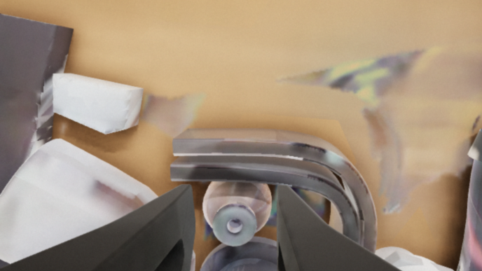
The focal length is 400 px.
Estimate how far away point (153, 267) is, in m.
0.072
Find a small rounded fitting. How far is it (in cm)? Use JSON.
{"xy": [225, 216], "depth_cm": 10.9}
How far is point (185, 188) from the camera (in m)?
0.096
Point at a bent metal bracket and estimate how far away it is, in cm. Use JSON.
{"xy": [230, 143], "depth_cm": 10.7}
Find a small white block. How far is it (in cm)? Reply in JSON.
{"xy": [92, 104], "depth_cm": 11.5}
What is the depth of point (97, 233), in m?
0.064
